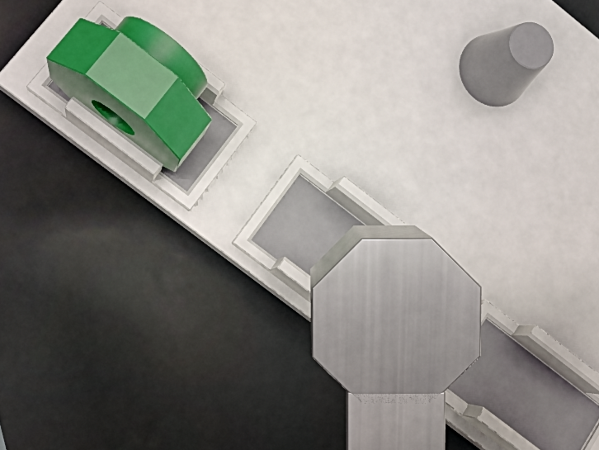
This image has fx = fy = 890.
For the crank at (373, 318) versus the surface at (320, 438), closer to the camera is the crank at (373, 318).
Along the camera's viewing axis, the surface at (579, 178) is 28.5cm out.
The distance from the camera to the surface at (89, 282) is 25.6cm.
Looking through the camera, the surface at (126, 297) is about 25.8cm away.
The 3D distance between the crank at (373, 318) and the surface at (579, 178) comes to 18.1cm.
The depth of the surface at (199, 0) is 26.4cm.
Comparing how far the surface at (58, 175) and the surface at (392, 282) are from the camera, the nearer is the surface at (392, 282).
